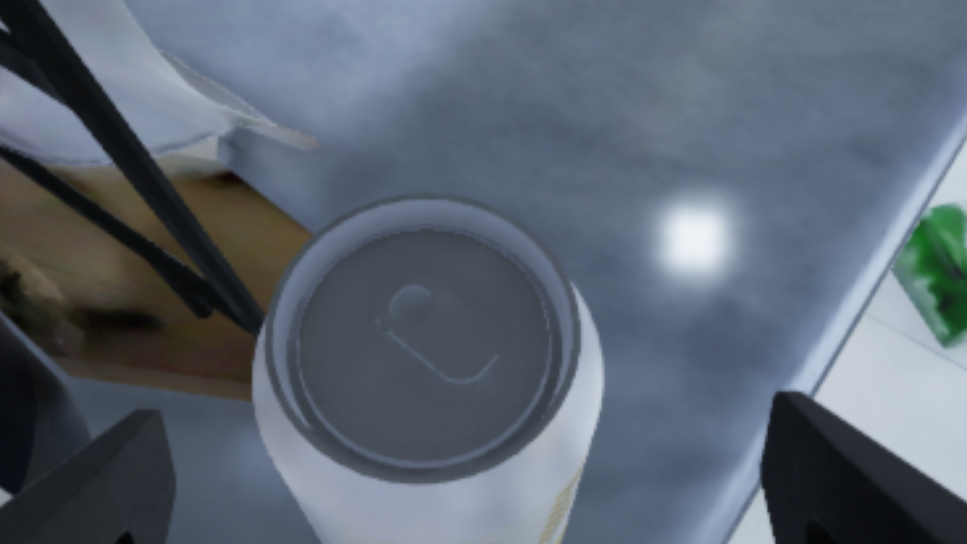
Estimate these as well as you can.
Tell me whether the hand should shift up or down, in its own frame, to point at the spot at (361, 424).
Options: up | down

down

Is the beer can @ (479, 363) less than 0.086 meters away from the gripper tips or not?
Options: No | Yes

Yes

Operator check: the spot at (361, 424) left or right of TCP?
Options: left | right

left

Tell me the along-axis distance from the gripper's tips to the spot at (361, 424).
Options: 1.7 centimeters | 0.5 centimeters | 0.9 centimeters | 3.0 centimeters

3.0 centimeters

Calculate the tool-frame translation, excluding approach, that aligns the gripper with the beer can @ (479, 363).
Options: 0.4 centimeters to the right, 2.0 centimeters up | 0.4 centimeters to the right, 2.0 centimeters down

0.4 centimeters to the right, 2.0 centimeters down

